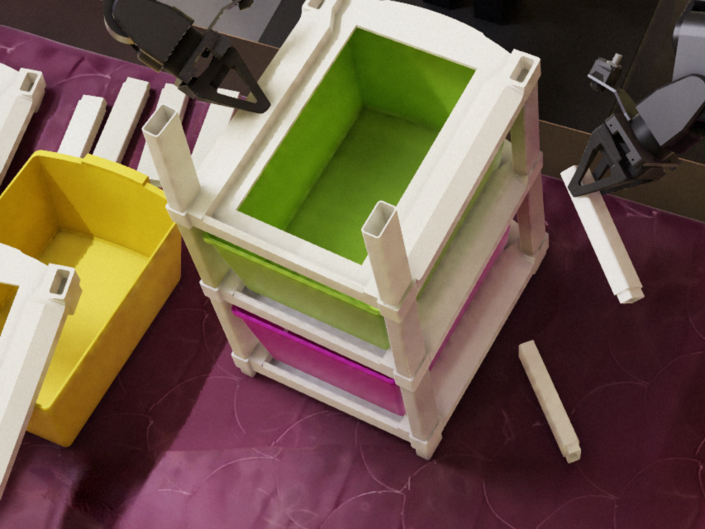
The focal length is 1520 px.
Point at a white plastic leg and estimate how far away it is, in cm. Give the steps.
Pixel: (622, 269)
Edge pixels: (572, 166), (633, 302)
Size in the image = √((633 - 572)² + (302 - 166)²) = 149 px
Real size ≈ 16.6 cm
Distance = focal length × real size / size in the image = 1520 × 16.6 / 149 = 169.3 cm
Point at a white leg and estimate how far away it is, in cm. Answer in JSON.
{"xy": [116, 140], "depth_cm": 216.9}
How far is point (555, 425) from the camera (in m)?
1.906
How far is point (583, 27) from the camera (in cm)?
256.3
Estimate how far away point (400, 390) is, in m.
1.821
